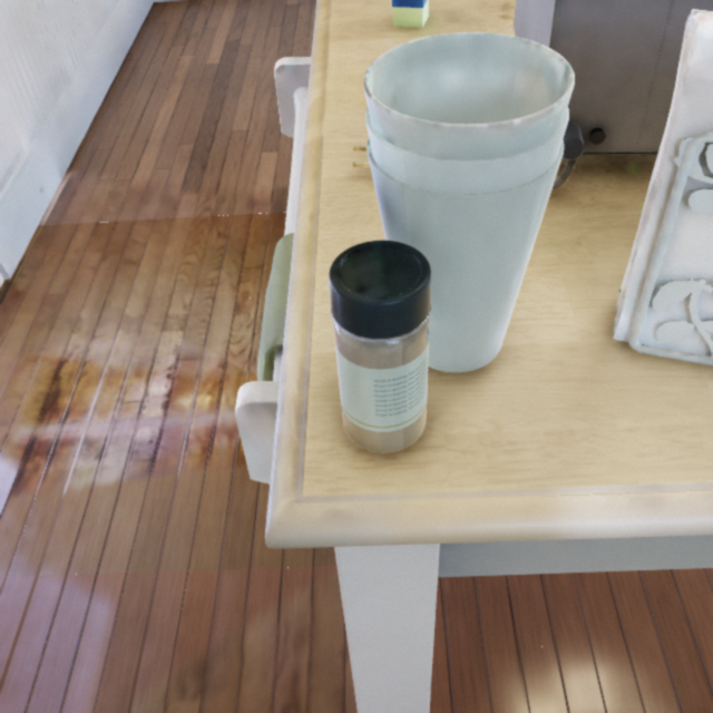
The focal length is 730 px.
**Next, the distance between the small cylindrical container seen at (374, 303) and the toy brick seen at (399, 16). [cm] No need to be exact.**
56 cm.

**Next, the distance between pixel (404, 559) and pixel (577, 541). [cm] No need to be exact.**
10 cm.

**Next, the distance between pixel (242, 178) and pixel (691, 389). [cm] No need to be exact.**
205 cm.

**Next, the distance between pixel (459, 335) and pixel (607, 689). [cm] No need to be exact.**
100 cm.

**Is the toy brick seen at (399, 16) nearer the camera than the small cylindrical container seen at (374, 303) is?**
Nope.

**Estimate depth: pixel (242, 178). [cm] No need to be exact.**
228 cm.

